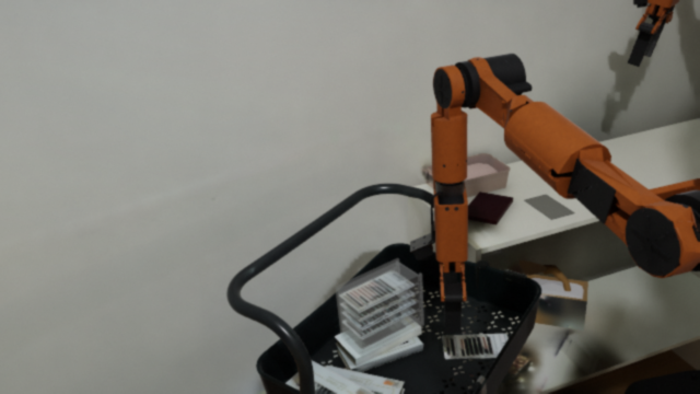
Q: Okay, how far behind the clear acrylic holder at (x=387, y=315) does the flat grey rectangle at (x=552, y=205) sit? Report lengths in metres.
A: 0.341 meters
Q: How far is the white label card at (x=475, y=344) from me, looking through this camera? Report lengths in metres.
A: 0.886 meters
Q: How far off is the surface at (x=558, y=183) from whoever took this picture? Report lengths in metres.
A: 0.549 meters
